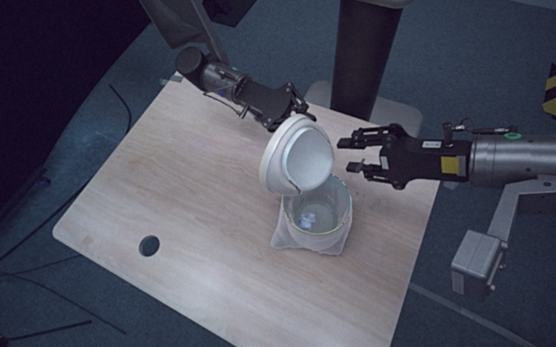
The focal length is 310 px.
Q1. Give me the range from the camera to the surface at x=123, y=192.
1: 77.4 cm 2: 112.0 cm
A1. 1

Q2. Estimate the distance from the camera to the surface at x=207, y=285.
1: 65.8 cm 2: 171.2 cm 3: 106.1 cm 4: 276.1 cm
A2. 1

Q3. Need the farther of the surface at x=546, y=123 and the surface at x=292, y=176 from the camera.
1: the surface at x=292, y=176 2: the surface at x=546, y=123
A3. 2

